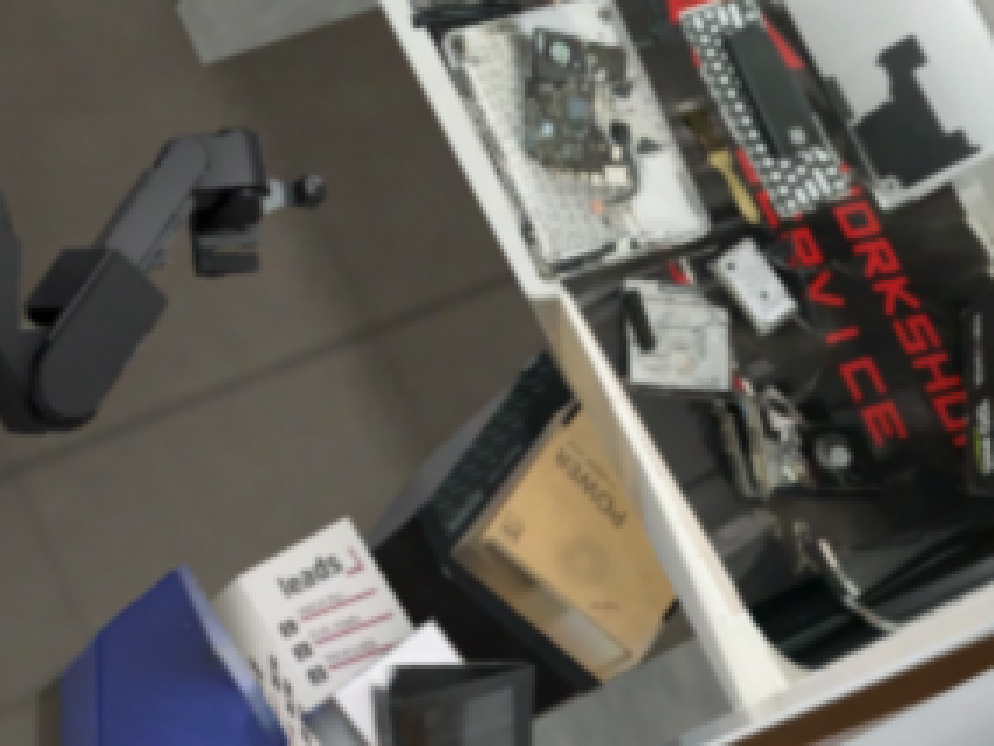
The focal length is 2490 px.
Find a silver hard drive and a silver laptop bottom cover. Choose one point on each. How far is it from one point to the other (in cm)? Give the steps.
Silver hard drive: pixel (761, 299), depth ≈ 301.6 cm
Silver laptop bottom cover: pixel (908, 15), depth ≈ 309.9 cm
Offset across the image ≈ 40.6 cm
Depth offset = 309.9 − 301.6 = 8.3 cm
Distance = √(offset across the image² + depth offset²) = √(40.6² + 8.3²) = 41.4 cm
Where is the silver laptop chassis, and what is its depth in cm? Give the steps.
Position in the image: (624, 232)
Opposite edges: (525, 12), (628, 258)
Size in pixels = √((628 − 525)² + (258 − 12)²) = 267 px
Actual size ≈ 33.4 cm
Depth = focal length × actual size ÷ size in pixels = 2490 × 33.4 ÷ 267 = 311.5 cm
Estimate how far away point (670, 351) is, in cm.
295.9
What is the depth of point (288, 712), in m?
3.21
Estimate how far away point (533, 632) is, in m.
3.09
